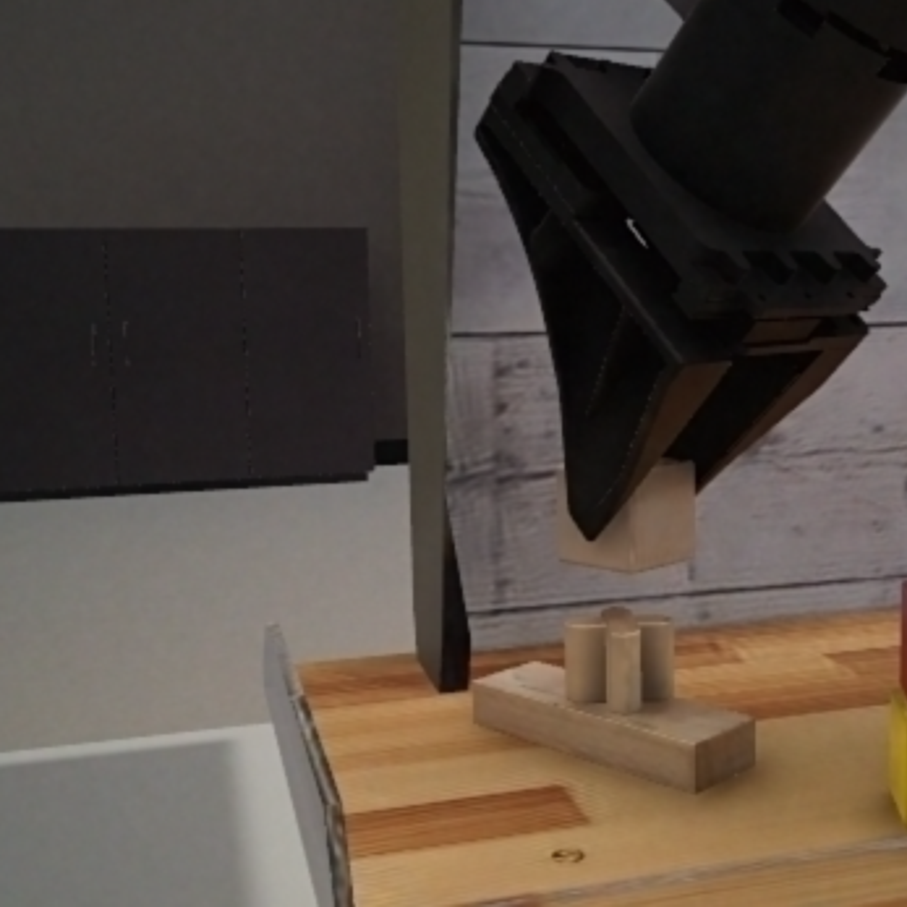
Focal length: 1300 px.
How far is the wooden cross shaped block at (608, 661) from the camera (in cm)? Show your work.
Physical span: about 3.3 cm
Opposite edges: (564, 661), (673, 661)
Apparent span = 673 - 564 = 109 px
Distance from the camera = focal length * physical span / apparent span = 1300 * 3.3 / 109 = 39.4 cm
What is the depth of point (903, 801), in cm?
33.2
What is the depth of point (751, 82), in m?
0.310
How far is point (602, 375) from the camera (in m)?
0.352
